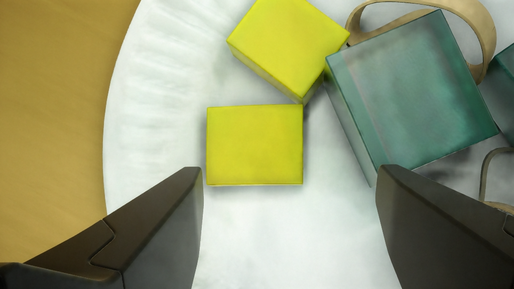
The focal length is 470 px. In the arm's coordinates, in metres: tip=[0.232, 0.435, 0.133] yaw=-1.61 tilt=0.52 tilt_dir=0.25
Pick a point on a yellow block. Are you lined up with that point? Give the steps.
Yellow block: pixel (252, 137)
Going straight down, the gripper lands at: (302, 185)
Offset right in the picture ≈ -0.017 m
Offset up in the picture ≈ 0.016 m
Picture right, in the arm's axes = (cos(yaw), sin(yaw)) = (cos(-1.61), sin(-1.61)) = (-0.039, -0.999)
Picture up, in the arm's axes = (-sin(yaw), cos(yaw)) = (0.999, -0.039)
Move = offset right × picture right + offset up × picture up = -0.017 × (-0.039, -0.999) + 0.016 × (0.999, -0.039) = (0.017, 0.016) m
Goal = tip + move = (0.232, 0.435) + (0.017, 0.016) = (0.249, 0.451) m
Distance to move = √(0.017² + 0.016²) = 0.023 m
Lined up (within 0.02 m)? 0.023 ≥ 0.02, so no
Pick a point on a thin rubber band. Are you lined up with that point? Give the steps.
Thin rubber band: pixel (483, 192)
Going straight down, the gripper lands at: (302, 185)
Offset right in the picture ≈ 0.058 m
Offset up in the picture ≈ -0.003 m
Picture right, in the arm's axes = (cos(yaw), sin(yaw)) = (cos(-1.61), sin(-1.61)) = (-0.039, -0.999)
Picture up, in the arm's axes = (-sin(yaw), cos(yaw)) = (0.999, -0.039)
Move = offset right × picture right + offset up × picture up = 0.058 × (-0.039, -0.999) + (-0.003) × (0.999, -0.039) = (-0.005, -0.058) m
Goal = tip + move = (0.232, 0.435) + (-0.005, -0.058) = (0.227, 0.377) m
Distance to move = √((-0.005)² + (-0.058)²) = 0.058 m
Lined up (within 0.02 m)? 0.058 ≥ 0.02, so no
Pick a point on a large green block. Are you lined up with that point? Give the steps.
Large green block: pixel (405, 77)
Going straight down, the gripper lands at: (302, 185)
Offset right in the picture ≈ 0.031 m
Offset up in the picture ≈ 0.030 m
Picture right, in the arm's axes = (cos(yaw), sin(yaw)) = (cos(-1.61), sin(-1.61)) = (-0.039, -0.999)
Picture up, in the arm's axes = (-sin(yaw), cos(yaw)) = (0.999, -0.039)
Move = offset right × picture right + offset up × picture up = 0.031 × (-0.039, -0.999) + 0.030 × (0.999, -0.039) = (0.029, -0.032) m
Goal = tip + move = (0.232, 0.435) + (0.029, -0.032) = (0.261, 0.403) m
Distance to move = √(0.029² + (-0.032)²) = 0.043 m
Lined up (within 0.02 m)? 0.043 ≥ 0.02, so no
